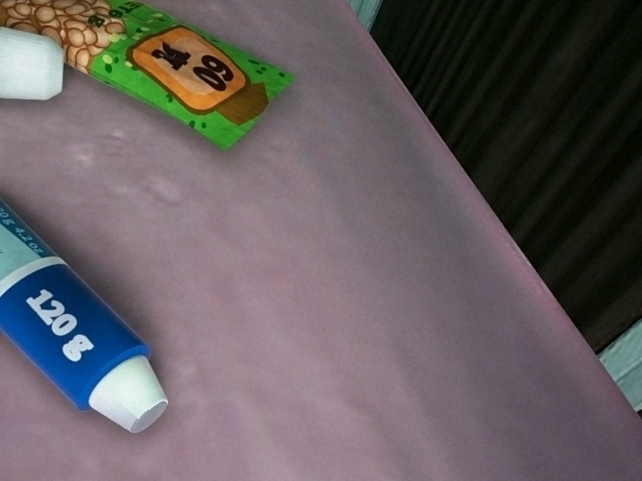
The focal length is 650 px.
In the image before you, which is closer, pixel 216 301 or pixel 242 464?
pixel 242 464

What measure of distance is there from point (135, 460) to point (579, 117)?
511 mm

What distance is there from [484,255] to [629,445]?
0.456 feet

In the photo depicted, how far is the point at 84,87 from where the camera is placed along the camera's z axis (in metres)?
0.408

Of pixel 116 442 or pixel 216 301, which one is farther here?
pixel 216 301

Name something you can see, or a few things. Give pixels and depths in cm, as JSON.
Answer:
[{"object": "toothpaste tube", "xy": [46, 290], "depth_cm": 27.1}]

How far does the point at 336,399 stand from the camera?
1.031 feet

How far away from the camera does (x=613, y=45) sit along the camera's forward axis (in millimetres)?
570

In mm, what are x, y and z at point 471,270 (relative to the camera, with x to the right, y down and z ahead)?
(96, 19, 411)

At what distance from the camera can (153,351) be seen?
0.300 meters

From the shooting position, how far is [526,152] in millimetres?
670

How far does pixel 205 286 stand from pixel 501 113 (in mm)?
471

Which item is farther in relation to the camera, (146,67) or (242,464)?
(146,67)

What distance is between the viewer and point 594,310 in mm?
610

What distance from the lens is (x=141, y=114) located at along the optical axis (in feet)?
1.340

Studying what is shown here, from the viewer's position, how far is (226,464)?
27.5 cm

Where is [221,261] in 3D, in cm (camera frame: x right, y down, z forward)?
(-5.4, 1.2, 34.9)
